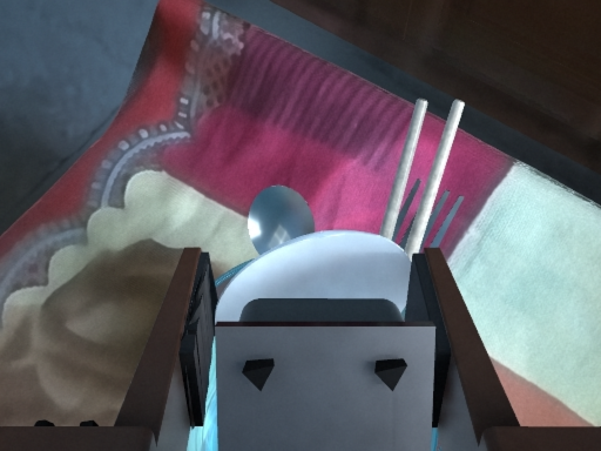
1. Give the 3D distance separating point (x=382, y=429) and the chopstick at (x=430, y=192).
19.8 centimeters
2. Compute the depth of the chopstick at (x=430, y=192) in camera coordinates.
26.8 centimeters
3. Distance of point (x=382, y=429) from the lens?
7.9 centimeters
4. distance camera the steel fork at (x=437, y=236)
29.1 centimeters
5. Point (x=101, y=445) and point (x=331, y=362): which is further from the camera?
point (x=101, y=445)
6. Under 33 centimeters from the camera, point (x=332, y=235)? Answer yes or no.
yes
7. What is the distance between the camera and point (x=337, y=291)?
18.5 centimeters
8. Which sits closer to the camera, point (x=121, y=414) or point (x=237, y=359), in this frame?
point (x=237, y=359)
